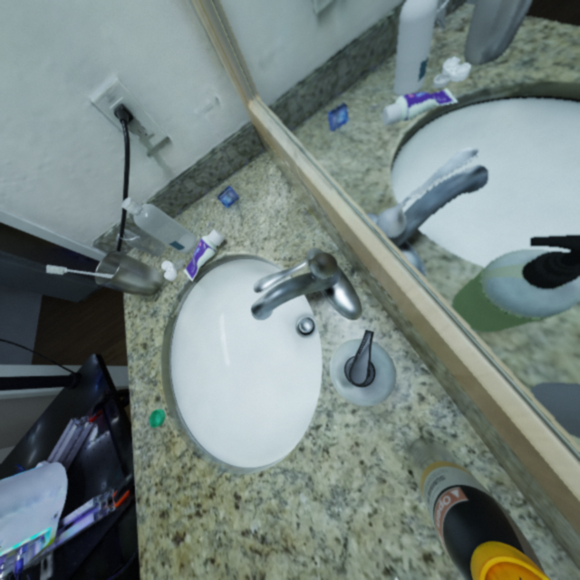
Please determine whether pixel <92, 417> is closer to the camera than the wall outlet at <149, 136>. Return a boolean.
Answer: false
How far is the metal cup at <128, 280> from where the picture was taken, in mm?
Answer: 460
whether the spray can at <457, 512> is farther from the viewer than the power cord at <126, 149>
Return a boolean.
Answer: false
Which is farther from the spot the photo was taken from, pixel <188, 561> or pixel <179, 31>?
Answer: pixel <179, 31>
What distance is pixel <440, 372> from the camera at, in mm?
Answer: 251
How far does the translucent bottle at <176, 238> lie from the point of view of this shot, in mm?
Answer: 502
